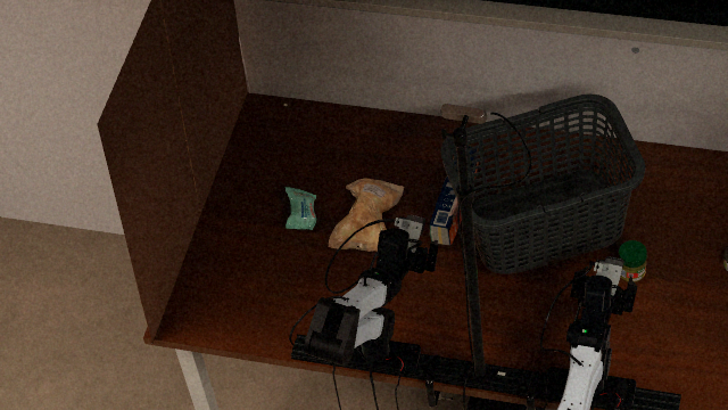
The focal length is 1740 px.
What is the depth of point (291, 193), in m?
4.342
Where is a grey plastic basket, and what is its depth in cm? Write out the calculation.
Location: (576, 199)
Edges: (532, 110), (575, 256)
Size in the image = √((575 − 532)² + (256 − 110)²) = 152 px
True size ≈ 36.2 cm
Depth = focal length × true size ÷ size in the image = 1740 × 36.2 ÷ 152 = 414.4 cm
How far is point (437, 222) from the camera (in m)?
4.204
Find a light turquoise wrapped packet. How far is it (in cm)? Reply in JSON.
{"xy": [303, 198], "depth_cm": 433.5}
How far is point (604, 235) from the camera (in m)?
4.123
